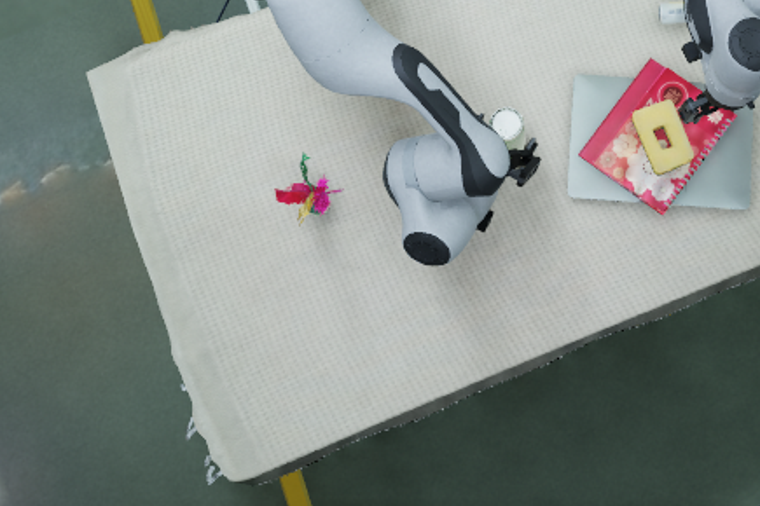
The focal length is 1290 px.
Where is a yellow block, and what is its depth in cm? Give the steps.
Pixel: (675, 156)
Edges: (650, 105), (676, 169)
Span in the image = sqrt((676 - 650)^2 + (169 - 105)^2) = 69 px
Actual span: about 11.4 cm
Depth = focal length * actual span / span in the image = 1290 * 11.4 / 69 = 213.1 cm
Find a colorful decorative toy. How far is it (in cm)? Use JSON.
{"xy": [304, 192], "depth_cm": 204.5}
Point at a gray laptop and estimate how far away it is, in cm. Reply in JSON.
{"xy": [584, 117], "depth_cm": 217.2}
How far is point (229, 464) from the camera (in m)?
2.03
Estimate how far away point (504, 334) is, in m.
2.09
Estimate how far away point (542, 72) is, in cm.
220.7
